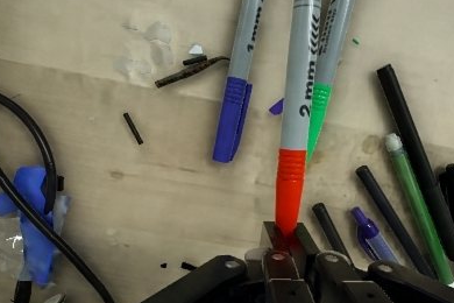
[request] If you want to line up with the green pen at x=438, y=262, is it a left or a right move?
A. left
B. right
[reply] B
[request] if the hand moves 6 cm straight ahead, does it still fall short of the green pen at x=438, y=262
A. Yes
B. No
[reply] B
